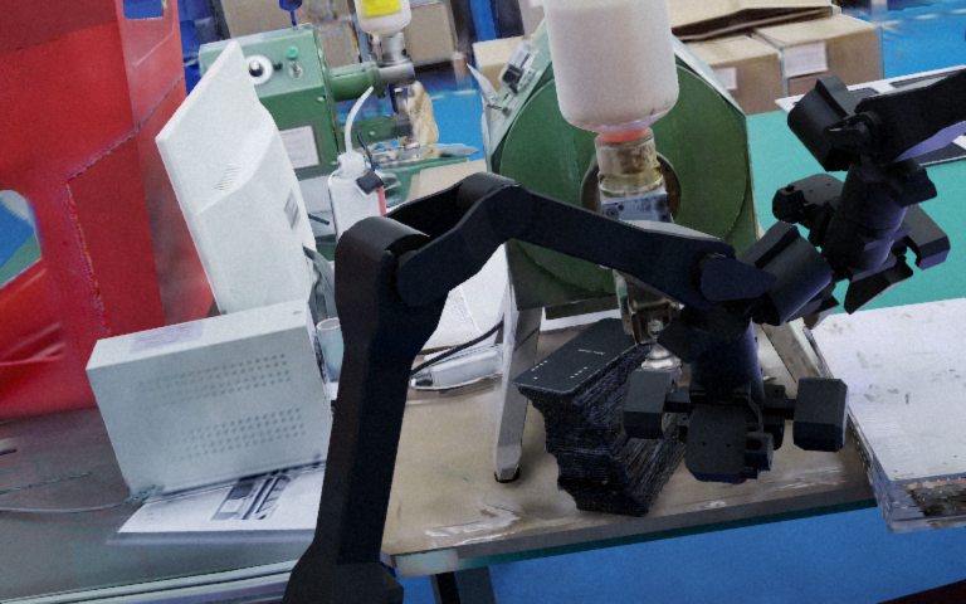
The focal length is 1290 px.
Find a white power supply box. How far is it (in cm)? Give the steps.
Position in the image: (195, 439)
Opposite edges: (104, 425), (328, 378)
Size in pixels = √((328 - 104)² + (425 - 378)²) = 229 px
Real size ≈ 22.5 cm
Distance = focal length · real size / size in pixels = 1290 · 22.5 / 229 = 126.7 cm
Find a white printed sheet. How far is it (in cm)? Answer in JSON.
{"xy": [183, 514], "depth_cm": 128.9}
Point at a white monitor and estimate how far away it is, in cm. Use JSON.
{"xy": [210, 154], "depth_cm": 138.1}
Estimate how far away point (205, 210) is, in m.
1.31
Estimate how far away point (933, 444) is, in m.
1.12
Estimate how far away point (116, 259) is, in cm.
149.6
